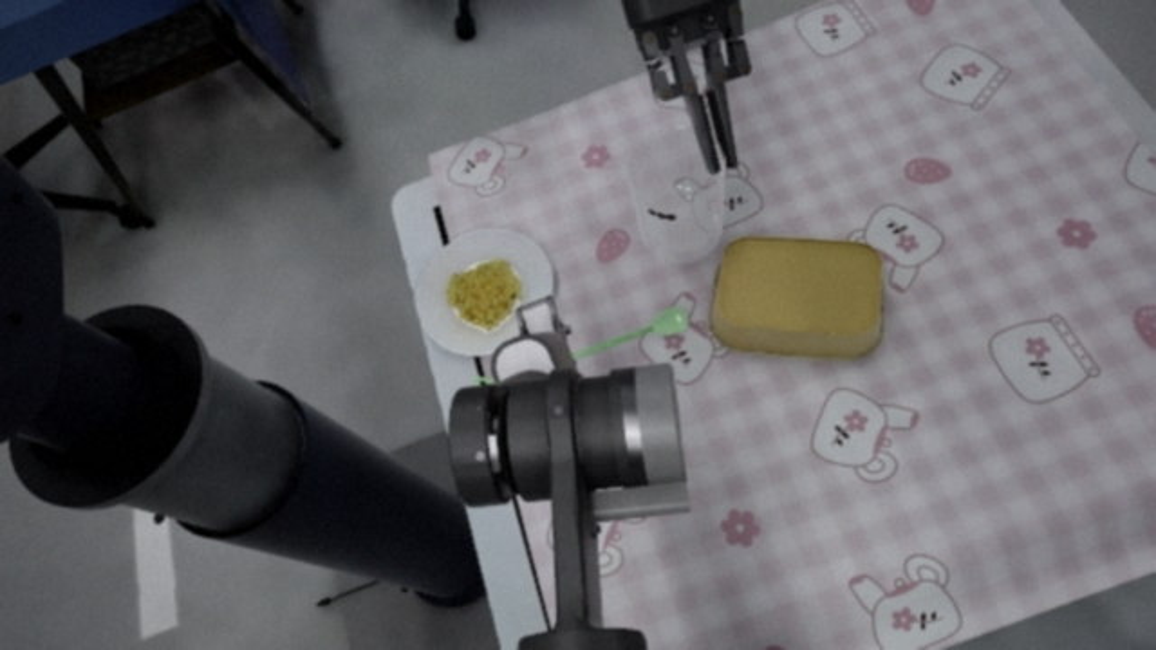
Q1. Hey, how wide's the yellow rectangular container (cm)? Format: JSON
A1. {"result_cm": 16.7}

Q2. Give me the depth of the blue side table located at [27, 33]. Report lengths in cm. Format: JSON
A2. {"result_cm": 157.4}

